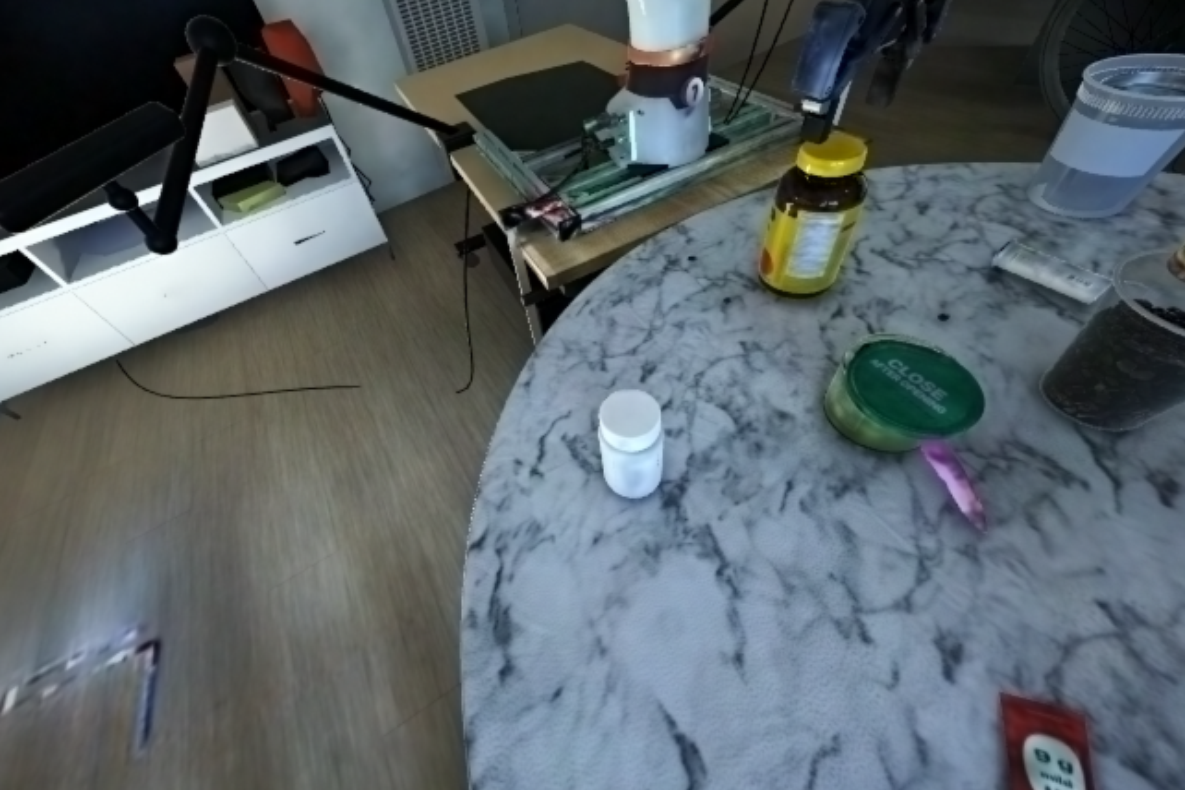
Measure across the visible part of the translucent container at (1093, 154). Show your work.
Real size: about 12.3 cm
Edges: (1083, 77), (1166, 164)
Apparent size = sqrt((1166 - 1083)^2 + (164 - 77)^2) = 120 px
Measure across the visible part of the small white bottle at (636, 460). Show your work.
Real size: about 4.7 cm
Edges: (603, 463), (662, 459)
Apparent size = sqrt((662 - 603)^2 + (463 - 459)^2) = 59 px
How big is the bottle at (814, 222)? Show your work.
Real size: about 13.5 cm
Edges: (797, 298), (825, 177)
Apparent size = sqrt((825 - 797)^2 + (298 - 177)^2) = 124 px
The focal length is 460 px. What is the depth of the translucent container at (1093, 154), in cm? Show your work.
Distance from the camera = focal length * real size / apparent size = 460 * 12.3 / 120 = 47.1 cm
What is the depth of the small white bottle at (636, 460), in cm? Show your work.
Distance from the camera = focal length * real size / apparent size = 460 * 4.7 / 59 = 36.6 cm
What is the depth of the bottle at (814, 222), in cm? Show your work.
Distance from the camera = focal length * real size / apparent size = 460 * 13.5 / 124 = 50.1 cm
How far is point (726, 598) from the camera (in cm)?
34.1
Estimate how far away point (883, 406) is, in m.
0.349
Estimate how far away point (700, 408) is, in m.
0.453
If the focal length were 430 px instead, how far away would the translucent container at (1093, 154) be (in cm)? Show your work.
Distance from the camera = focal length * real size / apparent size = 430 * 12.3 / 120 = 44.1 cm
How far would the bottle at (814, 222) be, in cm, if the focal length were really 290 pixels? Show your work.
Distance from the camera = focal length * real size / apparent size = 290 * 13.5 / 124 = 31.6 cm
